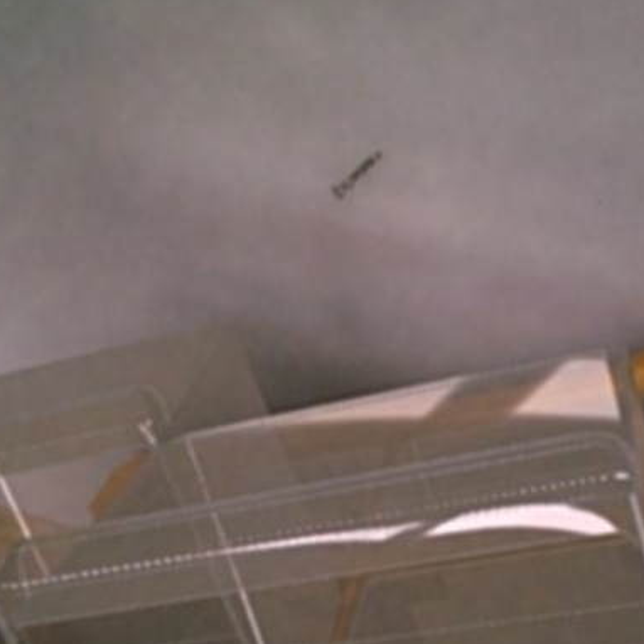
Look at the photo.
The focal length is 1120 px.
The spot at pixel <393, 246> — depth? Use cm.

Approximately 46.5 cm.

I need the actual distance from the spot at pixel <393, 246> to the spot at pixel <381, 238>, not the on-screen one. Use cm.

Approximately 0.6 cm.

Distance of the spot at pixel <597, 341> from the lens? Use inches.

Approximately 18.3 in.

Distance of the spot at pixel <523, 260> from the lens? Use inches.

Approximately 17.9 in.

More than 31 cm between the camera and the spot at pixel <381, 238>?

Yes.

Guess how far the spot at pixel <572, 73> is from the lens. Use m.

Approximately 0.421 m.

